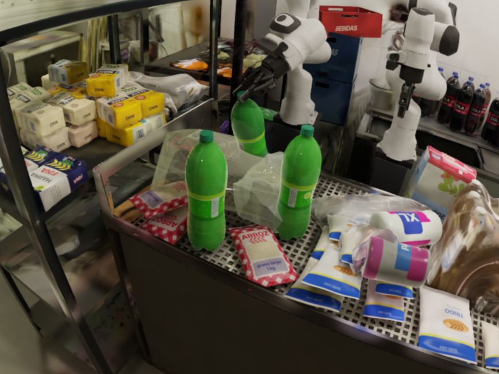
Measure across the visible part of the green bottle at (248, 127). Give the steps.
Real span ≈ 10.0 cm
Endpoints: (232, 130), (264, 126)
Span in the image = √((264 − 232)² + (130 − 126)²) = 32 px
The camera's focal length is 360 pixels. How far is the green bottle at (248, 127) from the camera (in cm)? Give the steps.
Distance from the camera = focal length × real span / span in the image = 360 × 10.0 / 32 = 112.5 cm
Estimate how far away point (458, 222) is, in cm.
77.6
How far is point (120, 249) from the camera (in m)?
1.093
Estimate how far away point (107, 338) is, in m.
1.477
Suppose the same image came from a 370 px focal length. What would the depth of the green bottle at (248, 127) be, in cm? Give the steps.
Distance from the camera = focal length × real span / span in the image = 370 × 10.0 / 32 = 115.6 cm
